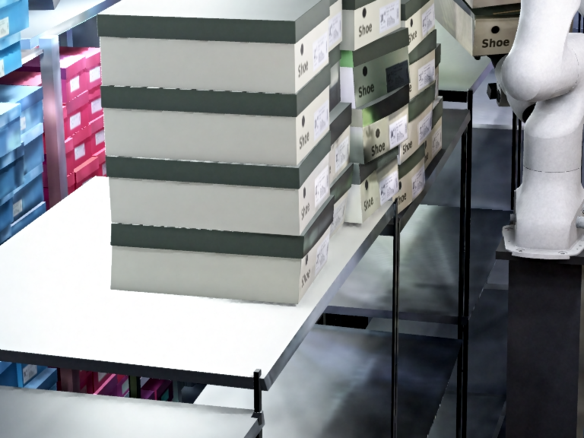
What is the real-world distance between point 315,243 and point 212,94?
12.78 inches

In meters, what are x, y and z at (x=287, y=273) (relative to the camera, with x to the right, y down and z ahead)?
(-0.008, 0.090, 2.985)

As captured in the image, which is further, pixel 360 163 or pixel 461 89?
pixel 461 89

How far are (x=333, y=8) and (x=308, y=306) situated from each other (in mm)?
565

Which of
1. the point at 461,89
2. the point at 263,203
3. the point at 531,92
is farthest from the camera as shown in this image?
the point at 461,89

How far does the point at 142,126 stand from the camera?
2974 millimetres

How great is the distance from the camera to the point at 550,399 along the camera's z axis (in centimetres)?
354.0

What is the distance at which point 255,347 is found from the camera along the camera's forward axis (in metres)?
2.826

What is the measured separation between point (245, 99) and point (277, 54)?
94 mm

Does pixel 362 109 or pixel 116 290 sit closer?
pixel 116 290

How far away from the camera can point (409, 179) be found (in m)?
3.715

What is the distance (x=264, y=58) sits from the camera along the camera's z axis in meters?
2.886

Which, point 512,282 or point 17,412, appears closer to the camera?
point 17,412

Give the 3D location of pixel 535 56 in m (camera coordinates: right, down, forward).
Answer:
(0.448, -0.298, 3.317)

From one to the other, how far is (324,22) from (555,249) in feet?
2.222

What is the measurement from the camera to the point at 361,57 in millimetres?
3349

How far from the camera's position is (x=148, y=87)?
294.9cm

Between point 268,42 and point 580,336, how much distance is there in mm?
1008

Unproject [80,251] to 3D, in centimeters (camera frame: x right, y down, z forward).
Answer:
(-38.4, 5.9, 326.8)

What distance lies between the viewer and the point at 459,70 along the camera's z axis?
186.04 inches

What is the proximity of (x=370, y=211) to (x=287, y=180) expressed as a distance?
0.562m

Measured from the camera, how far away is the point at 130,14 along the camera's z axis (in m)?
2.924

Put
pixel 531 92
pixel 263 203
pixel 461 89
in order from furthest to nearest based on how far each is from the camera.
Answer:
pixel 461 89 → pixel 531 92 → pixel 263 203
